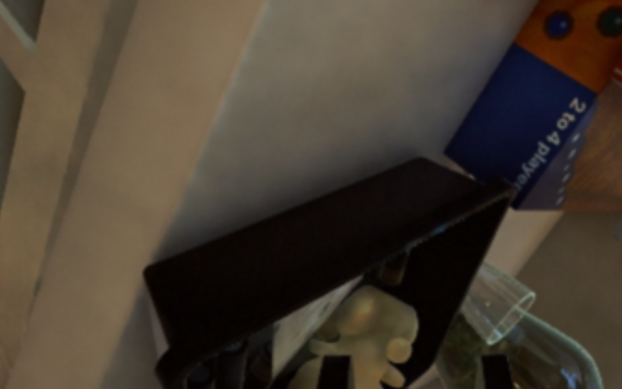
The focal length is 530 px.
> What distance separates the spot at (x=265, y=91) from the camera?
18.3 cm
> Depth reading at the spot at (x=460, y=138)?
27.2 cm
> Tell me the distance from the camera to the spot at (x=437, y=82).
23.8 cm
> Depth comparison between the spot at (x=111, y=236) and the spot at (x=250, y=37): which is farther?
The spot at (x=111, y=236)
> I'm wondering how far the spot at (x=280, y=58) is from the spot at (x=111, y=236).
9.9 cm
